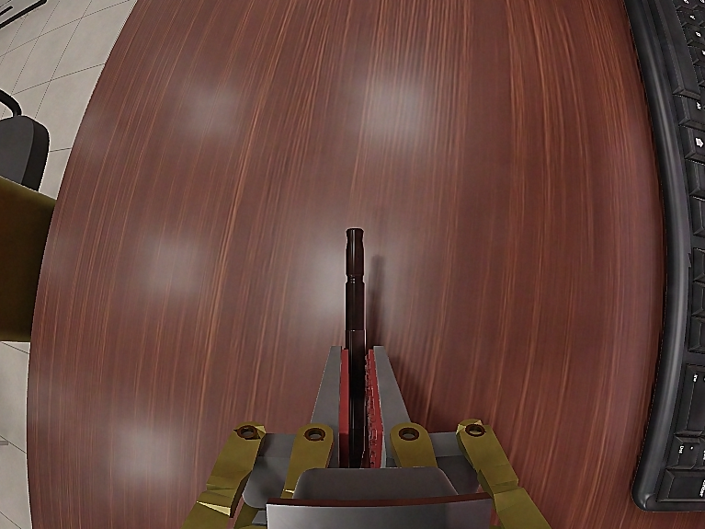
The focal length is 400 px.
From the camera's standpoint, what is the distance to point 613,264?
189 mm

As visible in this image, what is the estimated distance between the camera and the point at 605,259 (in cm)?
19.0

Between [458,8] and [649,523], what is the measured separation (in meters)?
0.35

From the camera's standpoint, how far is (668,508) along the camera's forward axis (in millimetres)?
141

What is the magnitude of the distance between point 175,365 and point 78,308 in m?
0.10

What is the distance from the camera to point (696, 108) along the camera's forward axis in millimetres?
175

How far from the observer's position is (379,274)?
20.9 cm

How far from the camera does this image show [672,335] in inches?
6.47

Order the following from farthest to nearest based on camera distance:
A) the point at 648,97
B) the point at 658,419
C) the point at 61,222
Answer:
the point at 61,222
the point at 648,97
the point at 658,419

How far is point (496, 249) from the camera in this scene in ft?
0.66

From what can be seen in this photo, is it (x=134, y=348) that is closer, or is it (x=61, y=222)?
(x=134, y=348)

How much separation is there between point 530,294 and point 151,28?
362mm

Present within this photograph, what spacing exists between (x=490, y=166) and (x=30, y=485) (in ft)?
1.37

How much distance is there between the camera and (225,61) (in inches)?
10.08

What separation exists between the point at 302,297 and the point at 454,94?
0.15 metres

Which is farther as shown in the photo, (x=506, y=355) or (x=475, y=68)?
(x=475, y=68)

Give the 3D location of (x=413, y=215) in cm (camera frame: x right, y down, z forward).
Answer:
(3.2, -2.6, 21.2)

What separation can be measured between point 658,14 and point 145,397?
44.0 cm

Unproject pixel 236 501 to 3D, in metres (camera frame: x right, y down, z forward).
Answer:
(-0.028, 0.057, 0.082)

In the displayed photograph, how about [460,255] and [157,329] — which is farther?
[157,329]

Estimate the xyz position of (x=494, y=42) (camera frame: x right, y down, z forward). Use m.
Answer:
(0.093, -0.146, 0.225)

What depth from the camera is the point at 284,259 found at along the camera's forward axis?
219mm

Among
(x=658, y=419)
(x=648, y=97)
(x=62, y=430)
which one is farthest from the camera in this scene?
(x=62, y=430)
